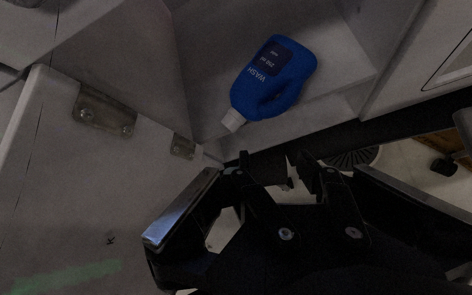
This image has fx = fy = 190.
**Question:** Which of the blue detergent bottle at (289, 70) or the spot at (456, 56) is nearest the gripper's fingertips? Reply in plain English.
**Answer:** It's the blue detergent bottle at (289, 70).

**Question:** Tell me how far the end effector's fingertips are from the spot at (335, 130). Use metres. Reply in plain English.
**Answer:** approx 0.249 metres

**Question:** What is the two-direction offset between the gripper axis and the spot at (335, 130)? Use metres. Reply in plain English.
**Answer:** Move the gripper 0.156 metres right and 0.033 metres down.

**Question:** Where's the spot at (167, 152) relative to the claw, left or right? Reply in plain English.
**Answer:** The answer is left.

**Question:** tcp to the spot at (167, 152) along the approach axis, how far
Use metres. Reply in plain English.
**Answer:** 0.029 metres from the fingertips.

